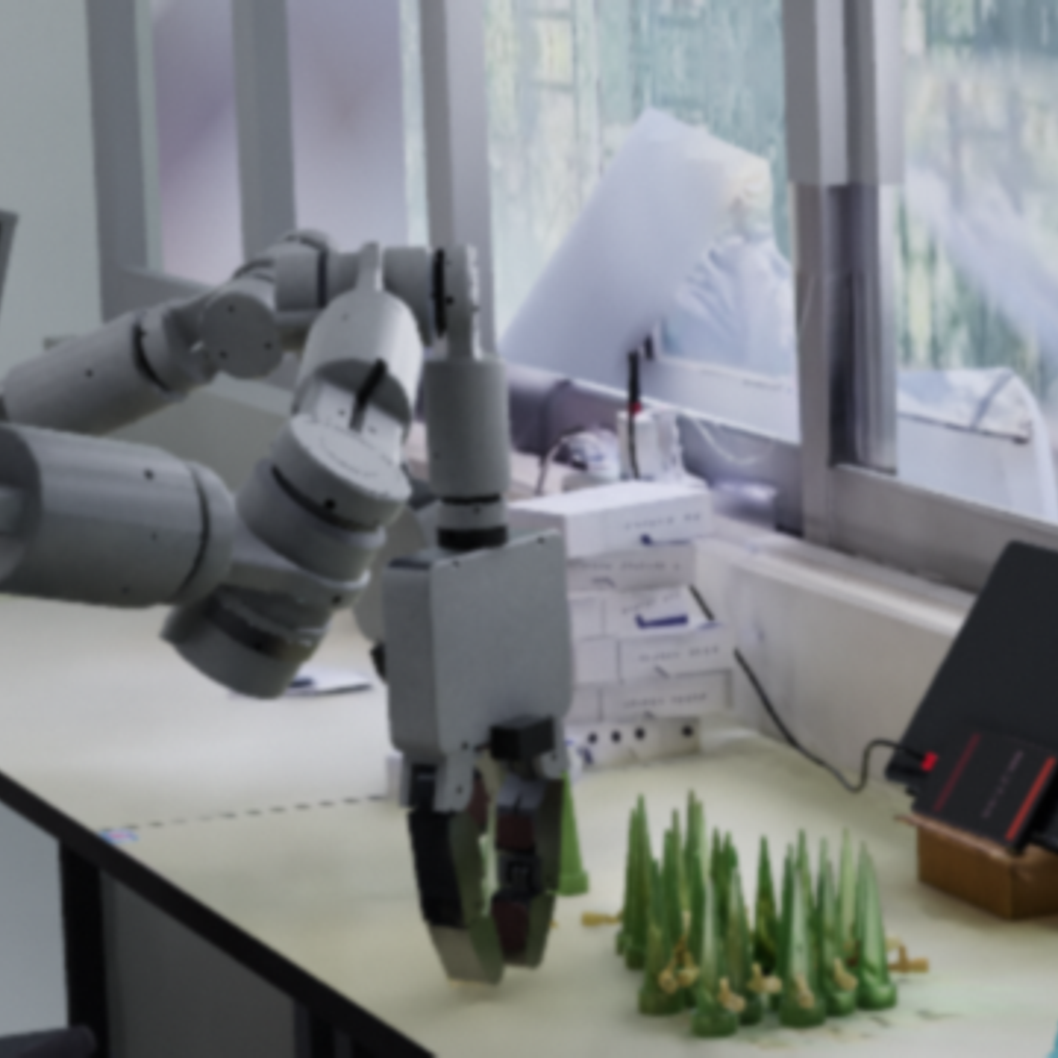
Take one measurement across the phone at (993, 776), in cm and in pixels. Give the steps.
Physical size ≈ 7.7 cm
Edge pixels: (971, 833), (1010, 734)
Size in pixels = √((1010 - 971)² + (833 - 734)²) = 106 px
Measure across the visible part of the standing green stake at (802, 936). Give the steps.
Physical size ≈ 10.0 cm
Edge pixels: (802, 869), (802, 1027)
Size in pixels = 1027 - 869 = 158 px
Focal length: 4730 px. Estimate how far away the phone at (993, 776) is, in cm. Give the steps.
Distance from the camera = focal length · physical size / size in pixels = 4730 · 7.7 / 106 = 343.6 cm
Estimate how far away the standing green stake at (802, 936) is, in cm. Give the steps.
Distance from the camera = focal length · physical size / size in pixels = 4730 · 10.0 / 158 = 299.4 cm
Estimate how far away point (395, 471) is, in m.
2.77
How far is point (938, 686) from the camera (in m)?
3.44
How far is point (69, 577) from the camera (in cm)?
259.5
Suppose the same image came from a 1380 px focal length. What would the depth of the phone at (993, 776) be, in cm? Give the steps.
Distance from the camera = focal length · physical size / size in pixels = 1380 · 7.7 / 106 = 100.2 cm
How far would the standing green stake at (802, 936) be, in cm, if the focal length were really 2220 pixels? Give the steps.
Distance from the camera = focal length · physical size / size in pixels = 2220 · 10.0 / 158 = 140.5 cm
